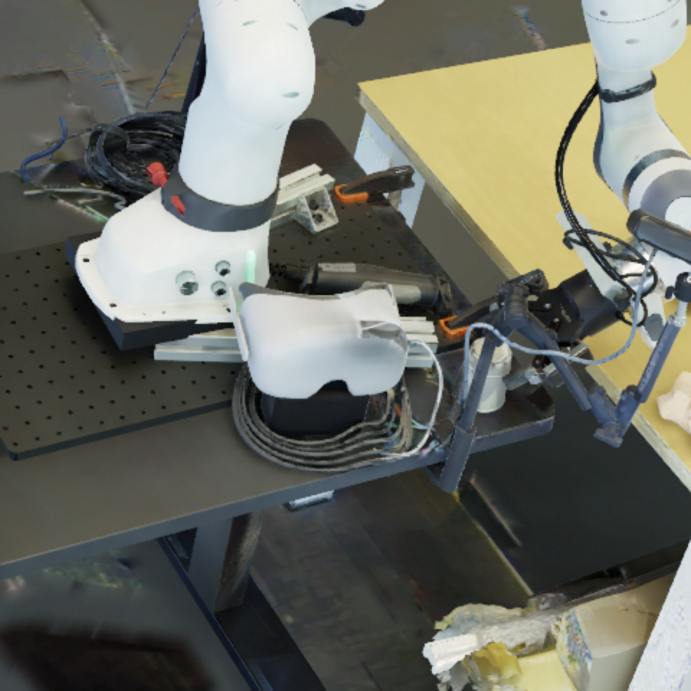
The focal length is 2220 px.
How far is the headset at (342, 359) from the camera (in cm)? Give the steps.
Physical span ≈ 18.1 cm
Edges: (241, 359), (405, 359)
Apparent span = 405 - 241 = 164 px
Depth = focal length × physical span / apparent span = 2220 × 18.1 / 164 = 245.0 cm
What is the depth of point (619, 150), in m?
2.571
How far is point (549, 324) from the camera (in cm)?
259.0
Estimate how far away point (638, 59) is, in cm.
238.7
